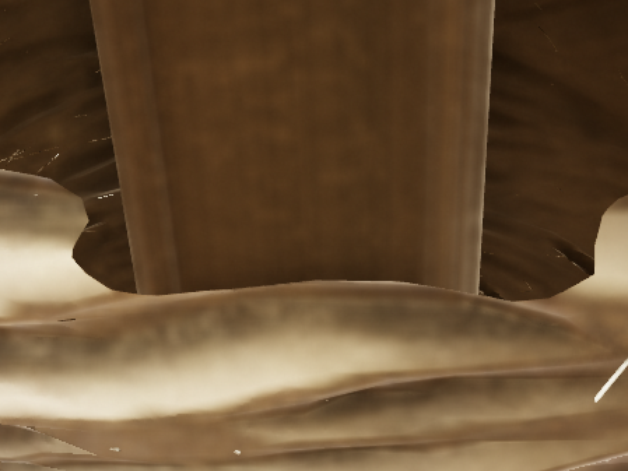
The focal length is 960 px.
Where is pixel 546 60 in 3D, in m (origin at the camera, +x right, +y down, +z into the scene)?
(0.020, -0.015, 0.085)

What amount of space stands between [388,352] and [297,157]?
0.084 feet

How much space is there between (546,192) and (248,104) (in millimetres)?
54

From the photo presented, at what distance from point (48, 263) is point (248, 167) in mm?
27

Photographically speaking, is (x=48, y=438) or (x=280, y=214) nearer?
(x=48, y=438)

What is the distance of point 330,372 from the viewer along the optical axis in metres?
0.019

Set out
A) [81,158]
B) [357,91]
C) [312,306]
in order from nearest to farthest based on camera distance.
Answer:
1. [312,306]
2. [357,91]
3. [81,158]

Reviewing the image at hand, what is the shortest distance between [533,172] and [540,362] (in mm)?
73

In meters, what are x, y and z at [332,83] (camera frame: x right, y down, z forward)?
(0.001, -0.007, 0.042)

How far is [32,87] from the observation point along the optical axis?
0.081 meters

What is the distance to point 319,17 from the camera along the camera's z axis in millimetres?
40

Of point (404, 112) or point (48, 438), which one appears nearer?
point (48, 438)

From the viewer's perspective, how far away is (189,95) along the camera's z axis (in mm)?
43

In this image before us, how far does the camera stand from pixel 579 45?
0.269ft

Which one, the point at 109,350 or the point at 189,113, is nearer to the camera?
the point at 109,350

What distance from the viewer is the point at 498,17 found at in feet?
0.279

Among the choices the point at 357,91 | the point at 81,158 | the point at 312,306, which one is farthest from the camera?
the point at 81,158

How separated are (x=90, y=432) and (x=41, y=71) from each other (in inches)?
2.57

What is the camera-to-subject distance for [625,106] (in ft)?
0.266

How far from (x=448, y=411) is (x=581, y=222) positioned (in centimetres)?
7.3

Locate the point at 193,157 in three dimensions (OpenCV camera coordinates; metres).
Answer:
(-0.006, -0.004, 0.045)

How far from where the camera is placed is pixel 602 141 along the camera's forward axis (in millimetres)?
83

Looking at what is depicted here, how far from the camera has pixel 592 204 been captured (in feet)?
0.286
